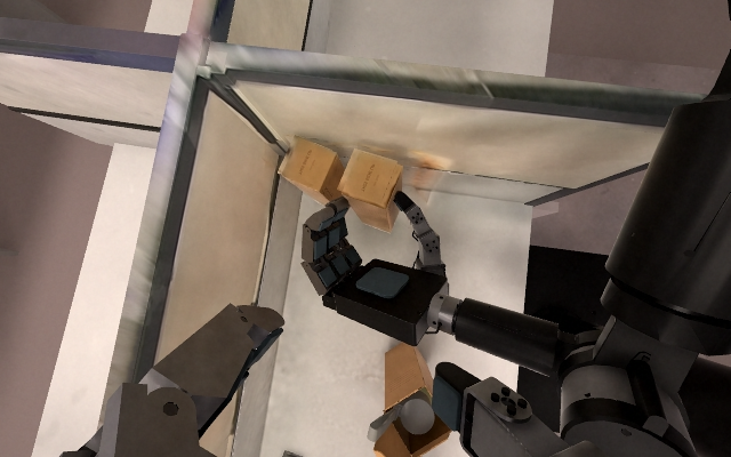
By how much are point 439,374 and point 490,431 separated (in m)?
0.035

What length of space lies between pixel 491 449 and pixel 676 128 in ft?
0.647

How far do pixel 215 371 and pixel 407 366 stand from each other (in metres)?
0.406

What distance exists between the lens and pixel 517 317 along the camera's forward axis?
26.8 cm

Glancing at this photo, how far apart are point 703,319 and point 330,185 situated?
393mm

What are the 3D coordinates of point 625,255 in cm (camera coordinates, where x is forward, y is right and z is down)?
(17.1, 16.7, 1.7)

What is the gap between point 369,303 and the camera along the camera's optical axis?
0.326 meters

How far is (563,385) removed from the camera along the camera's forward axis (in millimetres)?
213

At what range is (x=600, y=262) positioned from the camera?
86.4 centimetres

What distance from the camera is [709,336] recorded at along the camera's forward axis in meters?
0.149

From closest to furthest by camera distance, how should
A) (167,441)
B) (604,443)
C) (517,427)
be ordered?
(167,441) → (517,427) → (604,443)

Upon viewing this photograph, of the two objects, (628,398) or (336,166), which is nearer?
(628,398)

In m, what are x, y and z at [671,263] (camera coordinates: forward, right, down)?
(0.149, 0.170, 0.019)

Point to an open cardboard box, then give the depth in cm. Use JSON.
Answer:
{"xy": [409, 379], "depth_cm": 38.7}

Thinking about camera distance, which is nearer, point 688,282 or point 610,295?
point 688,282

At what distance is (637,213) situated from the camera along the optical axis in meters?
0.167

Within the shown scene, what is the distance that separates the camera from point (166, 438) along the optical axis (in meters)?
0.061

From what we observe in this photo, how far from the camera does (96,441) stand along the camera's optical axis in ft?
0.237

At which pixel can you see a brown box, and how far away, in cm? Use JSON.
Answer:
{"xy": [359, 183], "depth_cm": 34.8}
